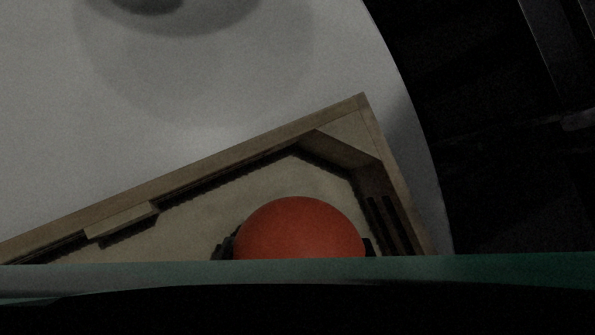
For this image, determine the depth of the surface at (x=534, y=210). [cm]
approx. 125.4 centimeters
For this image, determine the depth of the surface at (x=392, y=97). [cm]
approx. 27.9 centimeters
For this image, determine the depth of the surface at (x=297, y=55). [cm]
approx. 26.0 centimeters
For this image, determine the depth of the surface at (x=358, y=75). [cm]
approx. 27.2 centimeters
